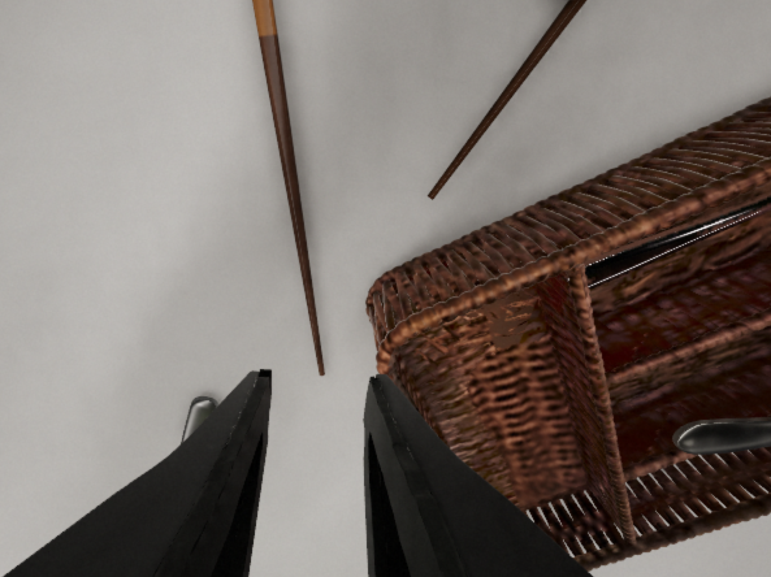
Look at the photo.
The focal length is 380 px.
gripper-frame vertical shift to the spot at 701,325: 1.5 inches down.
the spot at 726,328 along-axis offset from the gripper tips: 2.7 inches.
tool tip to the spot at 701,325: 7.9 inches.
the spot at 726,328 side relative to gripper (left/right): Right.
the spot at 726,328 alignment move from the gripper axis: 7.3 inches right and 1.3 inches down.
